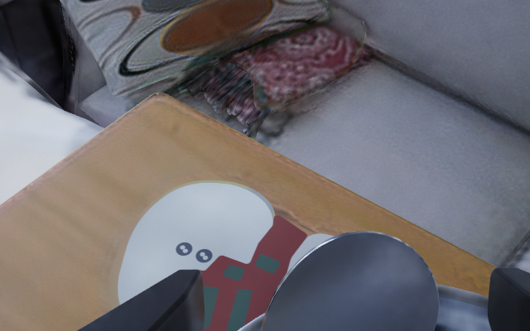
[request] Is the gripper currently to the right of point [256, 214], so that it must move left? Yes or no?
[reply] Yes.
[request] Does point [162, 137] appear on the left or right relative to the tool tip?
[reply] left
[request] Can you tell me the distance from the gripper's fingers to point [114, 220] in millimetres? Leave out the unit.
[reply] 200
[request] Guess how far point [162, 137] is from the lens. [millimetres] Leave out the unit.
[reply] 328
[request] What's the along-axis gap between the gripper tips and point [256, 214] in millimetres? Leave out the unit.
[reply] 174
